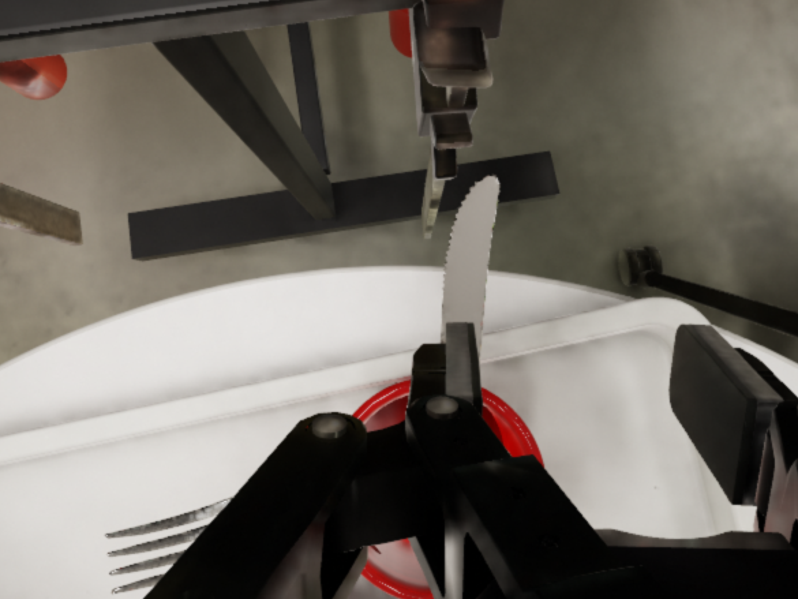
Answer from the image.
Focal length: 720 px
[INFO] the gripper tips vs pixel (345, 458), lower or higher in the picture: higher
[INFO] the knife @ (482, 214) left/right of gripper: left
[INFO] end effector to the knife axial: 8 cm
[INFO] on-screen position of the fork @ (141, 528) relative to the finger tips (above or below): below
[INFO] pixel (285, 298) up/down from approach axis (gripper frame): down: 7 cm
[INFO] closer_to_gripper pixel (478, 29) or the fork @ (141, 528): pixel (478, 29)
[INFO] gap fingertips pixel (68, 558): 32 cm
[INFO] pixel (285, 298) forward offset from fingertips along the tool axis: 21 cm
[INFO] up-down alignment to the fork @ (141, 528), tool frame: down: 9 cm
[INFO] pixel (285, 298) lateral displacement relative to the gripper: left: 11 cm
